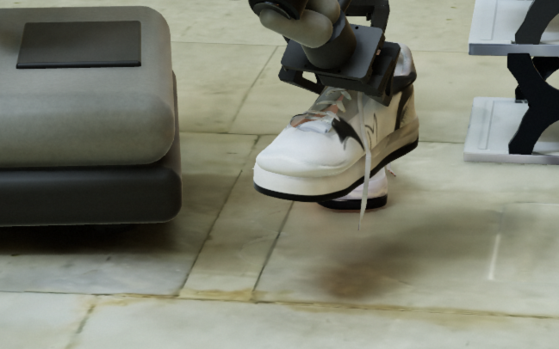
Tell me the distance between the spot at 365,186 and the spot at 156,202. Use meters.
=> ~0.28 m
Tell me the distance between the camera and the spot at 87,8. Use meters.
=> ~2.84 m
The spot at 431,27 and the spot at 365,186: which is further from the camera?
=> the spot at 431,27
Give me the range from the camera to the spot at 88,96. Use meters.
=> ~2.46 m
